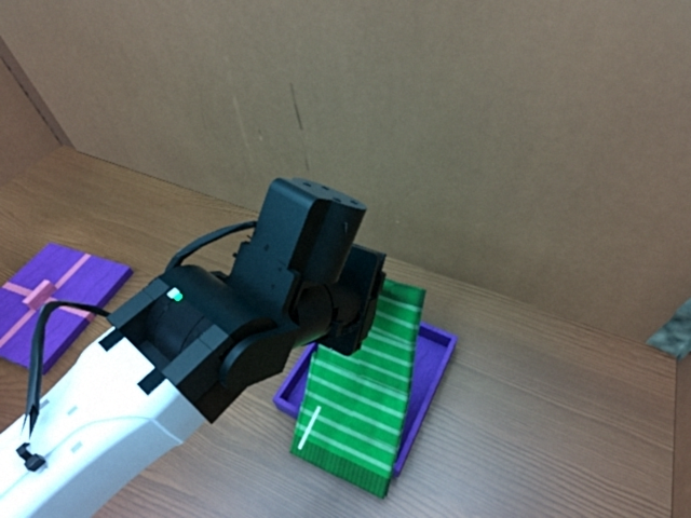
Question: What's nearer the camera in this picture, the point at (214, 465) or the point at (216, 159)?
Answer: the point at (214, 465)

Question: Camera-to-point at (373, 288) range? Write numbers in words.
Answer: three hundred ninety-eight millimetres

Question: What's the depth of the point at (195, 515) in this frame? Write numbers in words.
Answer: five hundred ninety-five millimetres

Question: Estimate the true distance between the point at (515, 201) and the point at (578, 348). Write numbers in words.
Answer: two hundred ninety-one millimetres

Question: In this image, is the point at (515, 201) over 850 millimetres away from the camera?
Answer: nope

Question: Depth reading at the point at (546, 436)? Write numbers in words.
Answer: six hundred thirty millimetres

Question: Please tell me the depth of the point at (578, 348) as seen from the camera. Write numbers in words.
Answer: seven hundred seventeen millimetres

